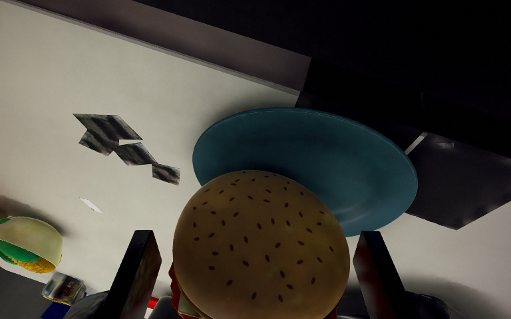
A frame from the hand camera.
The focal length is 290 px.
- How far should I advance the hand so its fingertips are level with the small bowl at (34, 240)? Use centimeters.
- Approximately 11.0 centimeters.
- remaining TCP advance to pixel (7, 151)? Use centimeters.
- Approximately 9.1 centimeters.
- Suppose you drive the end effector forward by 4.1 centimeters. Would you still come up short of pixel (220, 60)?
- No.
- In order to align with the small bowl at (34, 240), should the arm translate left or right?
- Left.
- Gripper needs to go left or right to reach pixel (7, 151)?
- Left.
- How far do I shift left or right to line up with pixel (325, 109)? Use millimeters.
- 27 millimeters to the right.
